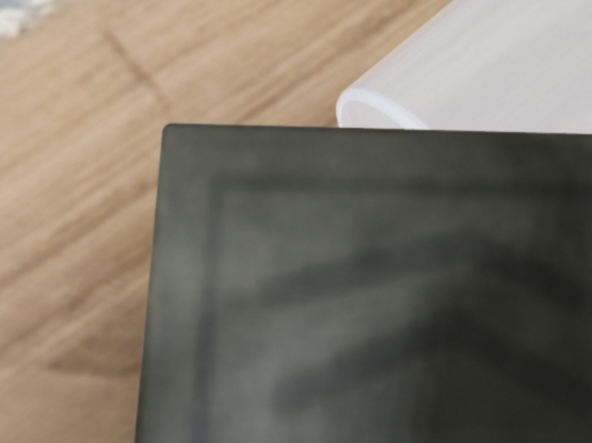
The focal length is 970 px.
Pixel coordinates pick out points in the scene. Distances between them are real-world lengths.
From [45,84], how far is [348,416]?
16.1 cm

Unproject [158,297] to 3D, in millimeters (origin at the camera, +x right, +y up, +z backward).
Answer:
(-11, -6, -79)

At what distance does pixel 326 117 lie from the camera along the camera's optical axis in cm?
21.3

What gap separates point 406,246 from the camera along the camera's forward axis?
80 mm

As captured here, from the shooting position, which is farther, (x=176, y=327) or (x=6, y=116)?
(x=6, y=116)

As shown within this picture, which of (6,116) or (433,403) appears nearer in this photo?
(433,403)

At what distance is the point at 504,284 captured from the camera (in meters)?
0.078

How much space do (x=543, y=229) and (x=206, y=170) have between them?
28 millimetres

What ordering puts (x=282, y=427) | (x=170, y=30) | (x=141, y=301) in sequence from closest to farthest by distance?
1. (x=282, y=427)
2. (x=141, y=301)
3. (x=170, y=30)

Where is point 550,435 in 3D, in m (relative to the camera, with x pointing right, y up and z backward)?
(0.020, -0.016, -0.074)

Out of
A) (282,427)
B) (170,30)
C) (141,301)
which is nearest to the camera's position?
(282,427)

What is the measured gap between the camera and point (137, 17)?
0.223 metres

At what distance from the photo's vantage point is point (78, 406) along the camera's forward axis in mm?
194

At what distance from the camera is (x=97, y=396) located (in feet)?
0.637

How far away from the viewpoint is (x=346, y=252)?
3.13 inches

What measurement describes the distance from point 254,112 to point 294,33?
0.070ft

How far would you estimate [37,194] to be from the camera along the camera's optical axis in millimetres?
209

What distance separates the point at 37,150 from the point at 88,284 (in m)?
0.033

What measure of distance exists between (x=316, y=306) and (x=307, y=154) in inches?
0.52

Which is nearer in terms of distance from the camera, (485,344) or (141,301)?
(485,344)

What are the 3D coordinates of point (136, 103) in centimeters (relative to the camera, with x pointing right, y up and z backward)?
(-3.5, 2.6, -21.5)

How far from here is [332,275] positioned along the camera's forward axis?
0.079 metres
